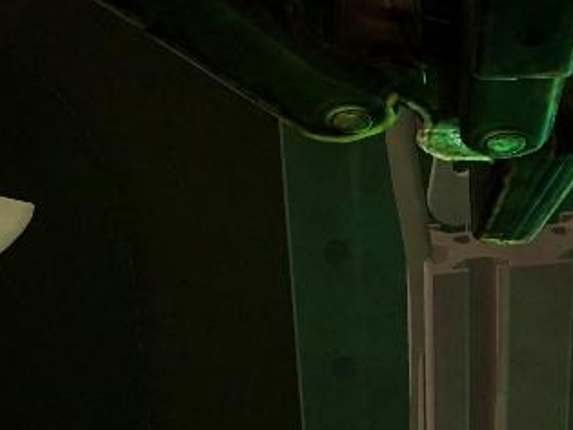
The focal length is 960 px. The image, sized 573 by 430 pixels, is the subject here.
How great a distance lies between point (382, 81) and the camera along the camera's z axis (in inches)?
4.59

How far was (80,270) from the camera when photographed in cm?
19.7

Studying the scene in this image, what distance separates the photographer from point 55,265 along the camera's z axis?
195 mm

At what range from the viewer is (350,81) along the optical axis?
0.11 meters

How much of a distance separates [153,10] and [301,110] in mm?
25

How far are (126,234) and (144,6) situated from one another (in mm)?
101

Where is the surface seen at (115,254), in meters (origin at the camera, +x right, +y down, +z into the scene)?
(-0.035, 0.008, 0.197)

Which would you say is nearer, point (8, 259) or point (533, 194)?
point (533, 194)

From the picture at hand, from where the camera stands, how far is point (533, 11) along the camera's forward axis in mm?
91

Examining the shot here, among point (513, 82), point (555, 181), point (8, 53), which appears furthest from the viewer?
point (8, 53)

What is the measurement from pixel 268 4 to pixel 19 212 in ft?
0.11

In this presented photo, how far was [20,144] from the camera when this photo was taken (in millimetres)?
187

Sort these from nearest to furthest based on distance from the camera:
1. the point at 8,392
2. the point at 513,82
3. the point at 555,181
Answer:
the point at 513,82 → the point at 555,181 → the point at 8,392

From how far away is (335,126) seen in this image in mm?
121

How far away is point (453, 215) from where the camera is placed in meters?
0.18

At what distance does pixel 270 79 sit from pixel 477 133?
0.03 meters

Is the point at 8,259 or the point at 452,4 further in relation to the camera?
the point at 8,259

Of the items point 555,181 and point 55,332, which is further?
point 55,332

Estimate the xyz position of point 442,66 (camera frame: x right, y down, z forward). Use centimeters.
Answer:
(1.9, -1.8, 11.8)

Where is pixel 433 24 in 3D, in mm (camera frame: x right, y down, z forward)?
(18, -23, 118)

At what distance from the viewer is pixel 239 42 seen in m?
0.10
